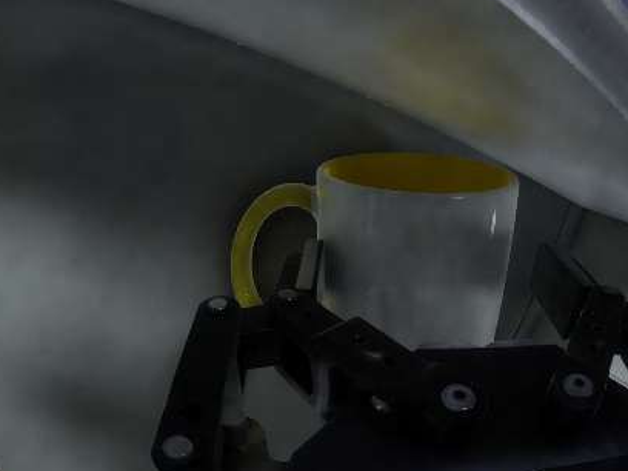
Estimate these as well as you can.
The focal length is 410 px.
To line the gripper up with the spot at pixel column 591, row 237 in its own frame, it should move 152 mm to the right and 41 mm down.
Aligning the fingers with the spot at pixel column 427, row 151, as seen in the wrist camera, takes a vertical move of 29 mm up.
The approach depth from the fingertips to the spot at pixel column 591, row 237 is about 99 mm.
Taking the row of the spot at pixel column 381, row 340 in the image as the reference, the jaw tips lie above it.
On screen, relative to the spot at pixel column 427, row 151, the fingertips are lower.
